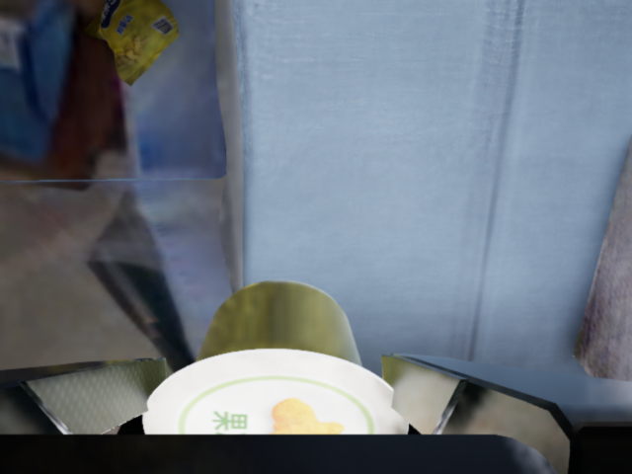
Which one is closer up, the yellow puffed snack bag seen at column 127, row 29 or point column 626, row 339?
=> point column 626, row 339
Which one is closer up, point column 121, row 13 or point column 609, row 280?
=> point column 609, row 280
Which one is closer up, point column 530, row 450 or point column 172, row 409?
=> point column 530, row 450
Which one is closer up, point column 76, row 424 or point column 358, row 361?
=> point column 76, row 424
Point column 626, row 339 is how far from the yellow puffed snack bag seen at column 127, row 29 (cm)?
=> 52.8
